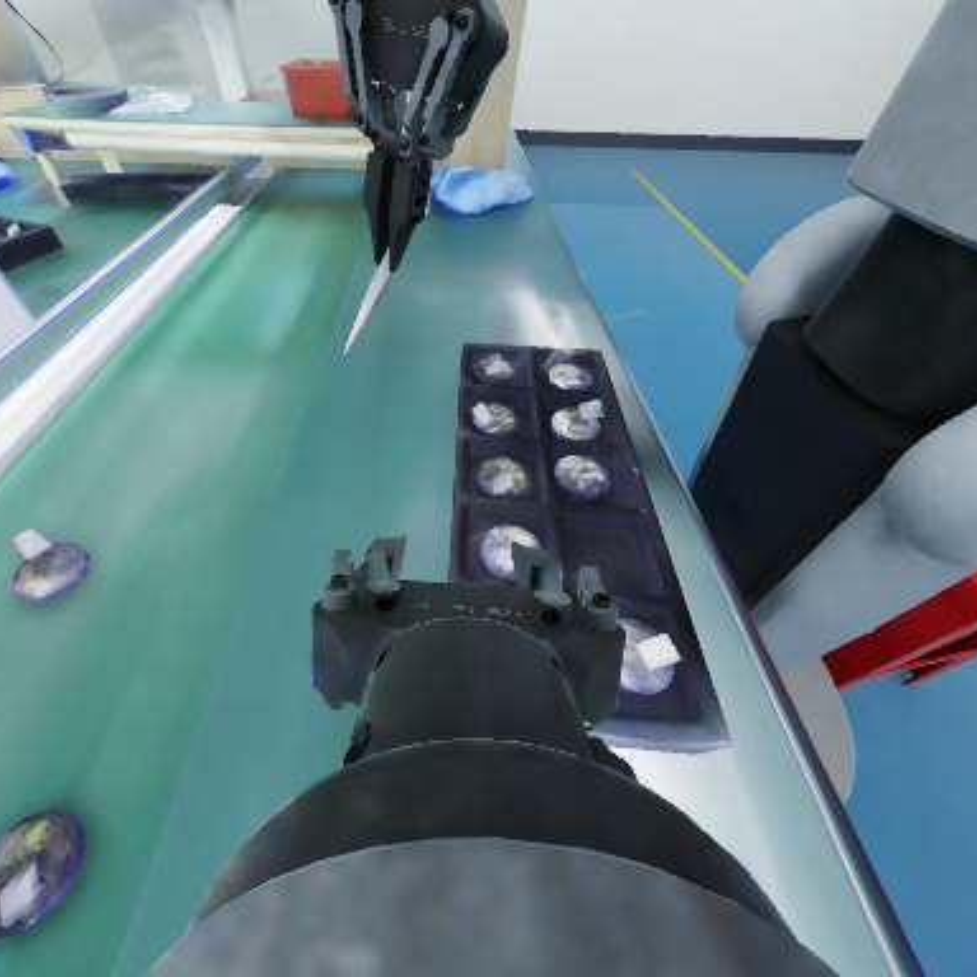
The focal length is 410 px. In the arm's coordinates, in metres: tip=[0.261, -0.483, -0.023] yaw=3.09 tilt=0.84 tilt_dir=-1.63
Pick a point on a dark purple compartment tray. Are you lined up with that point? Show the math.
Dark purple compartment tray: pixel (568, 525)
Going straight down, the gripper lands at: (455, 563)
Error right in the image ~ 0.083 m
Error up in the image ~ 0.048 m
Image right, in the arm's axes = (cos(yaw), sin(yaw)) = (cos(3.09), sin(3.09)) = (-0.999, 0.052)
Image up, in the arm's axes = (-sin(yaw), cos(yaw)) = (-0.052, -0.999)
Move = error right * image right + error up * image up = 0.083 * (-0.999, 0.052) + 0.048 * (-0.052, -0.999) = (-0.085, -0.044) m
Goal = tip + move = (0.261, -0.483) + (-0.085, -0.044) = (0.176, -0.527) m
Length of the move = sqrt((-0.085)**2 + (-0.044)**2) = 0.096 m
Lined up (within 0.02 m)? 0.096 >= 0.02, so no
